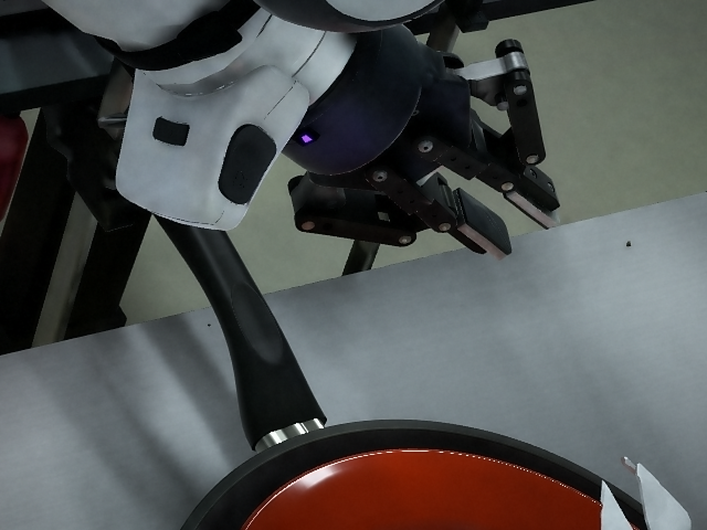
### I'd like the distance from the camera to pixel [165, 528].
About 4.4 ft from the camera.

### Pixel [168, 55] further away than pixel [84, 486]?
No.

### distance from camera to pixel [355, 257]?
Looks like 5.1 ft.

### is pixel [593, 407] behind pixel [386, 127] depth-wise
Yes.

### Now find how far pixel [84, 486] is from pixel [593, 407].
About 1.0 ft apart.

